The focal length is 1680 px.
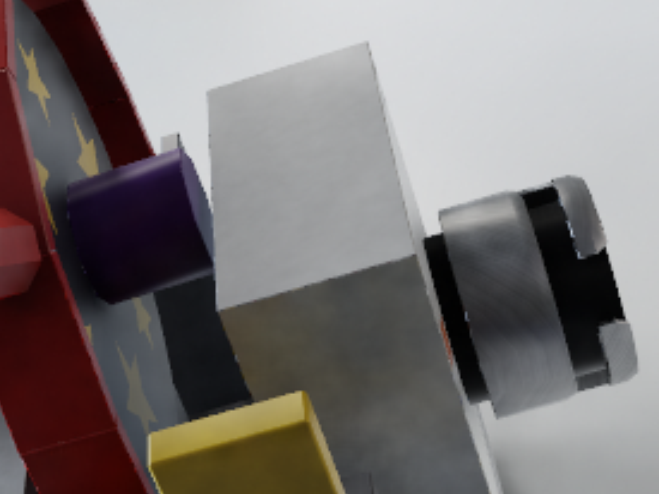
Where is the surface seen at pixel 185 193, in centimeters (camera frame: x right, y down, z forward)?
(-3.1, -1.2, 36.2)

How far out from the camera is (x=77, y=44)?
41.8 cm

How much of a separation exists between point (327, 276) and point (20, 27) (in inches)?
3.92

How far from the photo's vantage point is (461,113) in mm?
637

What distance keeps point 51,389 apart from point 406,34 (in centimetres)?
41.3

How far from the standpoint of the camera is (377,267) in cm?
33.0

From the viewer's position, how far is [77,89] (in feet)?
1.380

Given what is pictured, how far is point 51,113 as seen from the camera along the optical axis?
0.381 m

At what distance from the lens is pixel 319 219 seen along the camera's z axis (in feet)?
1.147

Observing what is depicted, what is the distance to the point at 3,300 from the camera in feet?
1.014

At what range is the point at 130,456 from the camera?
1.055 ft

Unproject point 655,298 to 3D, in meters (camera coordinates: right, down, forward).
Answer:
(0.098, 0.016, 0.514)

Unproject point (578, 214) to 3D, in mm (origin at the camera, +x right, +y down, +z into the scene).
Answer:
(55, -7, 376)

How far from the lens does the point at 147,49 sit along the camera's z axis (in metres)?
0.766

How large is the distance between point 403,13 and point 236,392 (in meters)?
0.281
